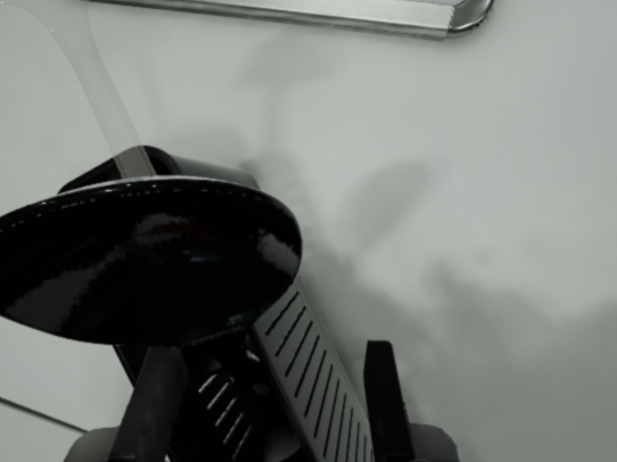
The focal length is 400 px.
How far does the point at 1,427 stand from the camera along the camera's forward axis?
33.6 cm

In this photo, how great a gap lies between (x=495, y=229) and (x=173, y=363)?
0.197 meters

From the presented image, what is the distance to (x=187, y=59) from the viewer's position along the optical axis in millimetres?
265

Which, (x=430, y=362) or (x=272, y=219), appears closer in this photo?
(x=272, y=219)

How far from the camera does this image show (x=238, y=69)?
0.259 m

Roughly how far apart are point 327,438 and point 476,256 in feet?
0.451

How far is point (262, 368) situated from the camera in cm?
15.5

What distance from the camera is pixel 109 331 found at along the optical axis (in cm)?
9.6

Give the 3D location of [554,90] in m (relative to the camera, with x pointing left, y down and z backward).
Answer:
(-0.137, -0.078, -0.223)

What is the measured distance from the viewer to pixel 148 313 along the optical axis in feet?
0.332

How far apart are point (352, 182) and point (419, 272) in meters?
0.071

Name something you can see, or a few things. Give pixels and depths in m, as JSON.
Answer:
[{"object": "black spoon", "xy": [133, 249], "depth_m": 0.089}]

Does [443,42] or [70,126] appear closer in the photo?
[443,42]

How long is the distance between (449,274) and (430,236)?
27 mm

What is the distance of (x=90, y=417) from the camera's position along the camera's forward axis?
0.316 m

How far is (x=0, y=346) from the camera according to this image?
32.6 cm

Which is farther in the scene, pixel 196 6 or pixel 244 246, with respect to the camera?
pixel 196 6

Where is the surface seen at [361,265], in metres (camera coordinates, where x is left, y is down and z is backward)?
(-0.034, 0.023, -0.257)
